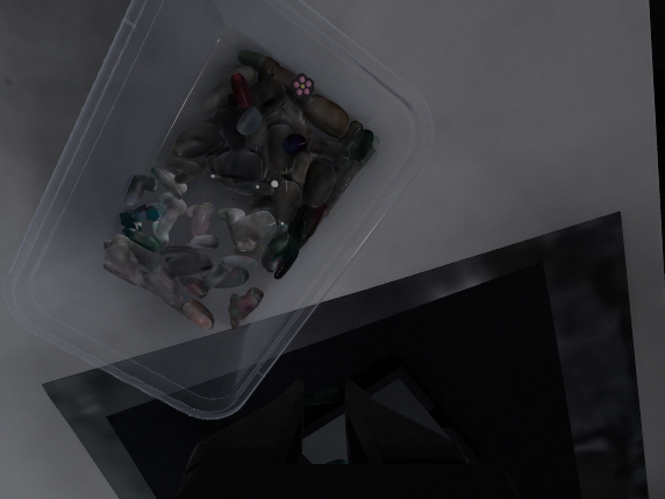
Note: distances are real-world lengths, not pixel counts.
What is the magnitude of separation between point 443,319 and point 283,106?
0.14 meters

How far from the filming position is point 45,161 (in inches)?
7.78

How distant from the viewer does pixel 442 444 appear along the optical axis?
0.302 feet

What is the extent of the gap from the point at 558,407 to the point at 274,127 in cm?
23.3

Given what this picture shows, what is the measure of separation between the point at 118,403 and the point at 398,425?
0.20 m

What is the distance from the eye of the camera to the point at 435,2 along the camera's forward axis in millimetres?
184

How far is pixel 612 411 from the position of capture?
25.1cm

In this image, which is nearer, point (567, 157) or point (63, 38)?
point (63, 38)

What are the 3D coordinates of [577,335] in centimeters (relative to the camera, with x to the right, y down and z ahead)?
(13.9, 4.9, 23.4)

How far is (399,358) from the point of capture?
9.18 inches

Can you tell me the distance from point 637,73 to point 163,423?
0.31 metres

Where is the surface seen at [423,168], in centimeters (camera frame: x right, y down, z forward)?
(4.5, -4.0, 20.4)

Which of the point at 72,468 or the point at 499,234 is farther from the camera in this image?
the point at 72,468

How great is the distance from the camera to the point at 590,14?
0.614ft

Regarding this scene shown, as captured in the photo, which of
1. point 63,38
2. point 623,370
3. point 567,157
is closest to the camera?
point 63,38

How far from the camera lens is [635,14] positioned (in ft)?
0.62

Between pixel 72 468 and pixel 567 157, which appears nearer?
pixel 567 157

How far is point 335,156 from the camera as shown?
19.2 centimetres

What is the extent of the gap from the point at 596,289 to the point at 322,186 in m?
0.16

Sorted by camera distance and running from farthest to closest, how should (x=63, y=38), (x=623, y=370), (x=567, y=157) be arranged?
(x=623, y=370), (x=567, y=157), (x=63, y=38)

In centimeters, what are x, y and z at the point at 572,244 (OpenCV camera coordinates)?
(12.6, -0.2, 21.8)

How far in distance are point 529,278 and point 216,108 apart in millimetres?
182

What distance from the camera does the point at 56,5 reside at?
0.586 feet
